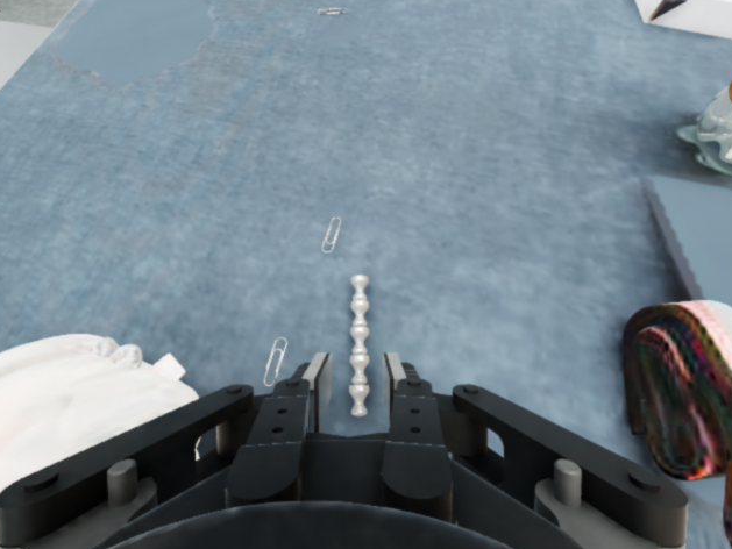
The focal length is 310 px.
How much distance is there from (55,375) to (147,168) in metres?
0.175

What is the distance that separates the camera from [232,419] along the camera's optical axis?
0.326 feet

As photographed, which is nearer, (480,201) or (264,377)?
(264,377)

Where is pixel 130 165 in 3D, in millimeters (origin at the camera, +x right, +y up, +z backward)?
(-179, 83, -239)

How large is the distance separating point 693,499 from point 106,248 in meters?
0.371

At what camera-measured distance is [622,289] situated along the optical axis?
0.199 meters

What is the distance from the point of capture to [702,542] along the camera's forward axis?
0.497 feet

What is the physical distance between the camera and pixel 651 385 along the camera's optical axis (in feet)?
0.530

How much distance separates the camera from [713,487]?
0.160 meters

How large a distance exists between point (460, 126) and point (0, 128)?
37.0 cm

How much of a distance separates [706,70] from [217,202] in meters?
0.421

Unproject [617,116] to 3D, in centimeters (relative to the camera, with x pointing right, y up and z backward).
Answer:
(20.2, 12.6, -25.1)

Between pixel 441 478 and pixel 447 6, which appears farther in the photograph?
pixel 447 6

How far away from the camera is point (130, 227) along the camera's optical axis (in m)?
0.219

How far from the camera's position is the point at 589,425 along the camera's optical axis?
17.1 centimetres

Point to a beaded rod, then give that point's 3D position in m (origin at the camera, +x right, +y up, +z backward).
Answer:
(357, 391), at (-0.004, -0.063, -0.168)

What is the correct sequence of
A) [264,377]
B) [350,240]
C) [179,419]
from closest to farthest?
[179,419], [264,377], [350,240]

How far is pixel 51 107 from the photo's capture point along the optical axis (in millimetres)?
261
